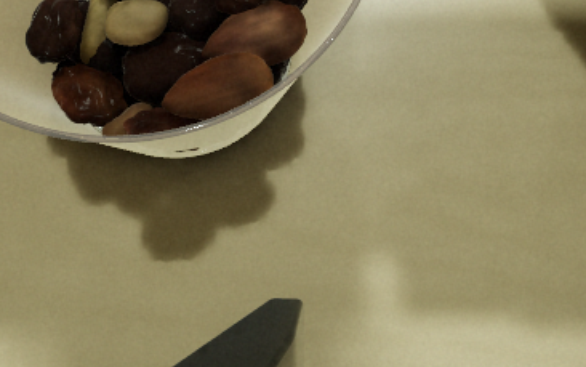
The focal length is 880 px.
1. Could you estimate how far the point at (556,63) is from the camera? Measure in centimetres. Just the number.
21.6
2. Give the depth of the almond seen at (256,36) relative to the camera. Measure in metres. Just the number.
0.186
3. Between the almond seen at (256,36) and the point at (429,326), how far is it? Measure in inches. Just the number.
3.0
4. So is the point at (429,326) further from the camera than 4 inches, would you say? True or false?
True.
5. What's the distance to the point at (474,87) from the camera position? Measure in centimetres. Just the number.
21.4
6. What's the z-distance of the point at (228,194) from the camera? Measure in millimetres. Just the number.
208
